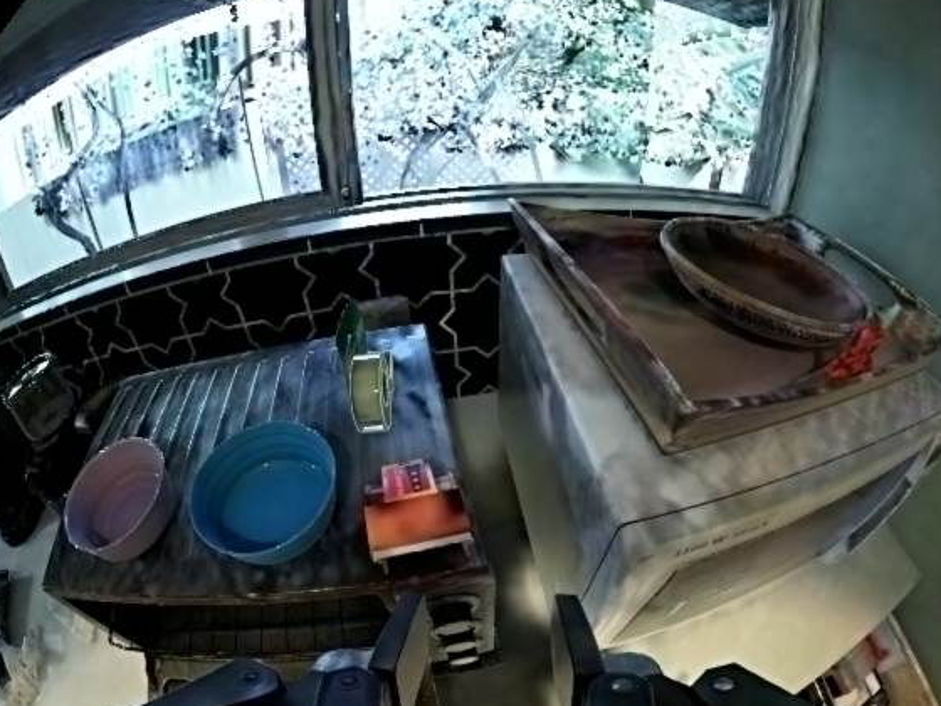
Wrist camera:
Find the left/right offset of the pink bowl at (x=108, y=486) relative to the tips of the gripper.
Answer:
Estimate: 14.0 inches left.
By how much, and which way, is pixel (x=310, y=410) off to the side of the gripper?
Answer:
It's 6.9 inches left.
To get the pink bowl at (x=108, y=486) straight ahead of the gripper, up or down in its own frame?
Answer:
Move the gripper down.
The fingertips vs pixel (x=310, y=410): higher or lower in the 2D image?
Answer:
The fingertips are lower in the 2D image.
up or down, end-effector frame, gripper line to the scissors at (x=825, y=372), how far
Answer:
3.0 inches up.
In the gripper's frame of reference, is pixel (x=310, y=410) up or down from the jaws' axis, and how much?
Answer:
That's 1.6 inches up, gripper frame.
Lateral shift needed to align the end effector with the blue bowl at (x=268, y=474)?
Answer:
About 7.3 inches left, I think.
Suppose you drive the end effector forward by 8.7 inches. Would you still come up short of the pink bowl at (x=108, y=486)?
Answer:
No
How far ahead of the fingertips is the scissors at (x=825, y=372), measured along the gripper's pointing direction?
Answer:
The scissors at (x=825, y=372): 7.2 inches.
